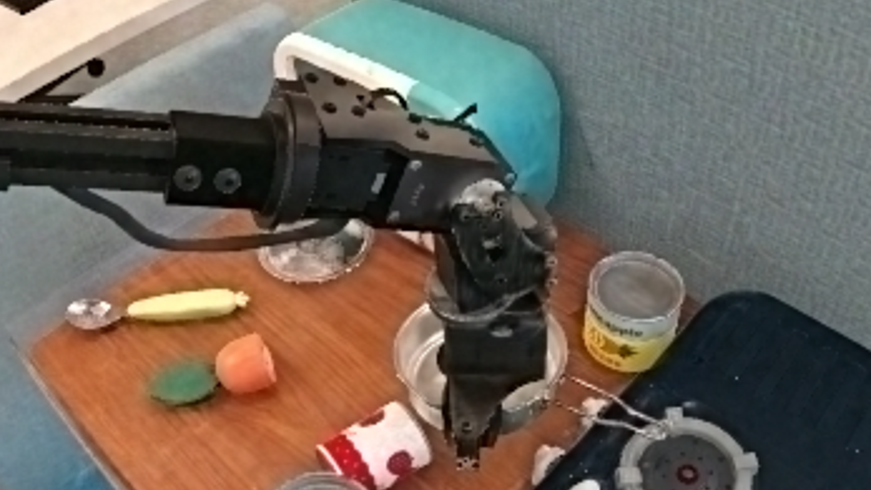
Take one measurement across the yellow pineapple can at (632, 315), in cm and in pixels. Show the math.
True span ≈ 8.5 cm
Opposite edges: (627, 371), (640, 251)
Span in the image = √((640 - 627)² + (371 - 251)²) = 121 px
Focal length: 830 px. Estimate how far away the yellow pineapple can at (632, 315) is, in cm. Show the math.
Distance from the camera = focal length · true span / span in the image = 830 · 8.5 / 121 = 58.3 cm
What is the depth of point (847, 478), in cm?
44.9
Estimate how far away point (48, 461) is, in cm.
80.3
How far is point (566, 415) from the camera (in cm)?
54.9
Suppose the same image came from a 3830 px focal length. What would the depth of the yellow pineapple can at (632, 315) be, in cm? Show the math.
Distance from the camera = focal length · true span / span in the image = 3830 · 8.5 / 121 = 269.0 cm
